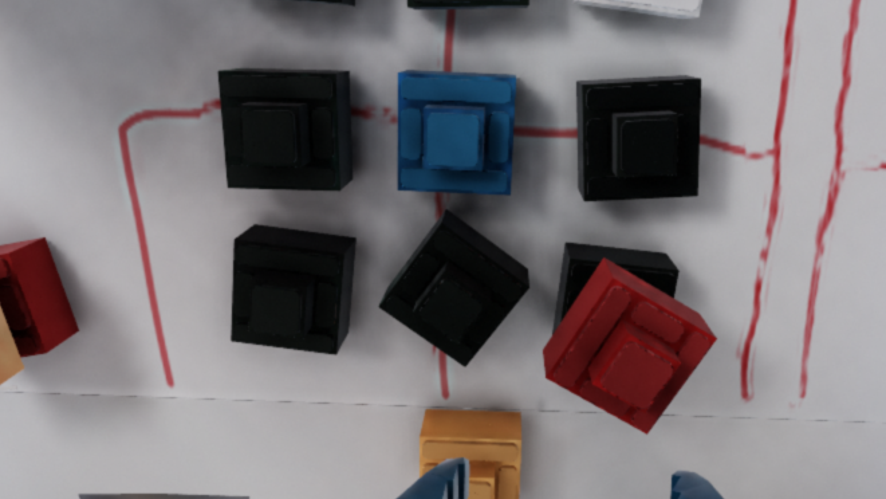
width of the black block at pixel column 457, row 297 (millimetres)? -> 33 mm
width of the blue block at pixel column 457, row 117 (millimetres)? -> 31 mm
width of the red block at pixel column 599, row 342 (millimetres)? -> 37 mm
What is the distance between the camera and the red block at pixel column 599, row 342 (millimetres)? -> 199 mm
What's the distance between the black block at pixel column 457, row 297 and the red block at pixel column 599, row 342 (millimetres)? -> 43 mm
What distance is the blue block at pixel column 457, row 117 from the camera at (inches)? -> 8.0 in
